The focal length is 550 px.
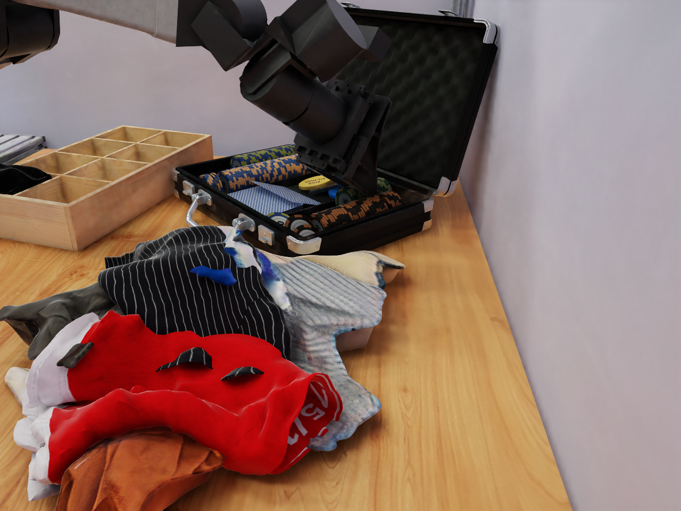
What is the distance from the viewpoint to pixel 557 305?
39.0 centimetres

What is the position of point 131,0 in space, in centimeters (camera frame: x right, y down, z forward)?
(-19.6, -23.9, 51.8)

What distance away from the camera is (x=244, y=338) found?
40.3 centimetres

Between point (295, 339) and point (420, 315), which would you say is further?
point (420, 315)

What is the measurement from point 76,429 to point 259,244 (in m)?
0.329

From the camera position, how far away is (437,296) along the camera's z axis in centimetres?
54.1

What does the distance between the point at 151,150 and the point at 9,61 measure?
212 mm

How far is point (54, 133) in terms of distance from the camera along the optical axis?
101.2 cm

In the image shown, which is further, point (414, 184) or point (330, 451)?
point (414, 184)

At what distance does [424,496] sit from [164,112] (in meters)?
0.841

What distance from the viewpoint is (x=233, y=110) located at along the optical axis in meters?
0.967

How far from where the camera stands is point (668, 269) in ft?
0.810

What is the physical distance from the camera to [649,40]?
276 millimetres

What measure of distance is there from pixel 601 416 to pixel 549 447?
7.4 cm

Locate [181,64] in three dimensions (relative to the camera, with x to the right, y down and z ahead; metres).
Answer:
(-0.270, -0.325, 0.938)

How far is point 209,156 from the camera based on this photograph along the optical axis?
0.852m

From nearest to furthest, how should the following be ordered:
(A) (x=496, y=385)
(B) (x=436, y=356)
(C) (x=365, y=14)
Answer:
(A) (x=496, y=385), (B) (x=436, y=356), (C) (x=365, y=14)
